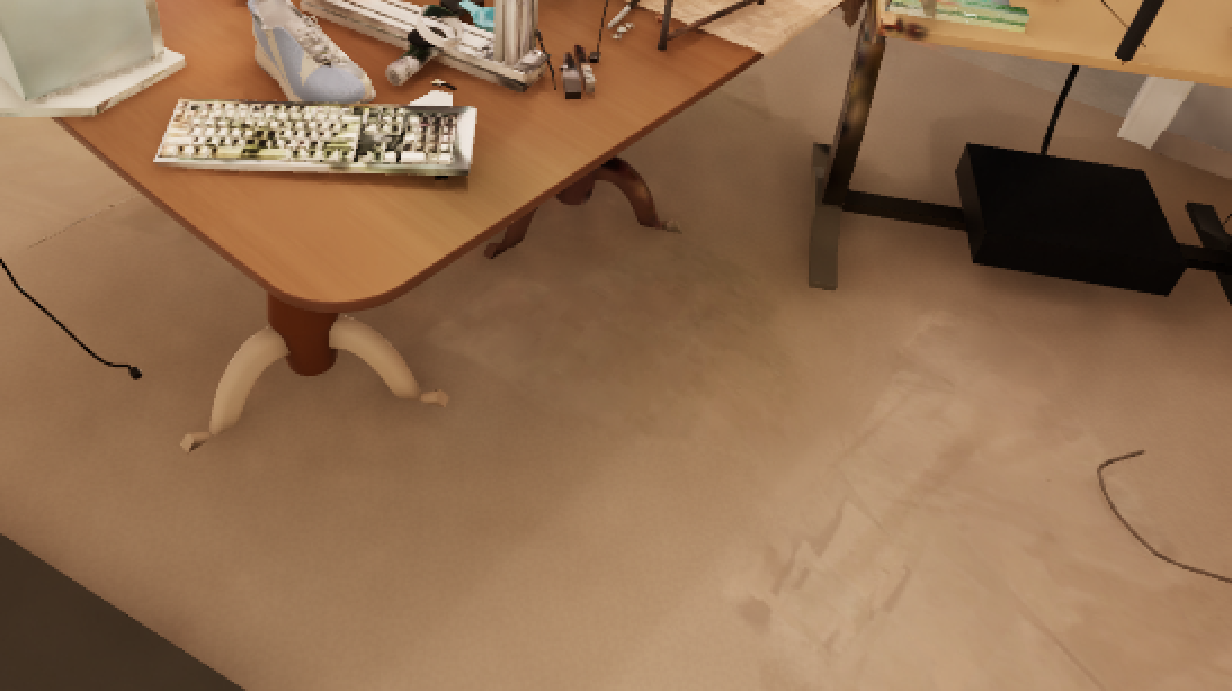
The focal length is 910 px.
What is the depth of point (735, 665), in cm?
161.3
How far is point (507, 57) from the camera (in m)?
1.495
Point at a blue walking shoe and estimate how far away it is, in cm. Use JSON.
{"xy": [289, 64], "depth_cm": 141.2}
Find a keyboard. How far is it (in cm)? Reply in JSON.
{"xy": [352, 127], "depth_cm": 134.3}
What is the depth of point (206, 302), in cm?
213.0
